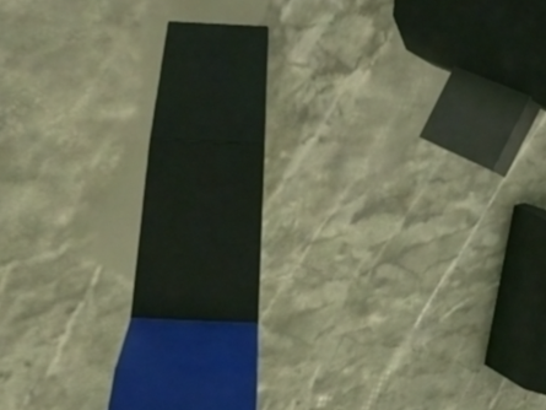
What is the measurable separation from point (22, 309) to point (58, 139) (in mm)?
56

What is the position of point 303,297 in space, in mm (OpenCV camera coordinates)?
(11, 35, 474)

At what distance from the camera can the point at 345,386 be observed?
0.506m

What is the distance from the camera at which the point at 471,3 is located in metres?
0.320

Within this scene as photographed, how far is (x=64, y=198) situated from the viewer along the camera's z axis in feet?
1.299

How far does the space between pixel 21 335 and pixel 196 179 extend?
0.812ft

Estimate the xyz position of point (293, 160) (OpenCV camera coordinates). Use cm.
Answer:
(0.7, -1.6, 44.7)

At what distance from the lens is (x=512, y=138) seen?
0.318m

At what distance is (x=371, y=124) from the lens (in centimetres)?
46.3

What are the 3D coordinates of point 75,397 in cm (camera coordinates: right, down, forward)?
(-6.7, 6.5, 42.6)

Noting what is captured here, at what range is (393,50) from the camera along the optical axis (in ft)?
1.499

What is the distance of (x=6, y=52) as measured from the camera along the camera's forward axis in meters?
0.367

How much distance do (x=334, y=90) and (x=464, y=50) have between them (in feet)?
0.401

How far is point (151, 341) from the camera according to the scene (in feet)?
0.487

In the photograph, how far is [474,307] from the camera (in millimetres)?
538
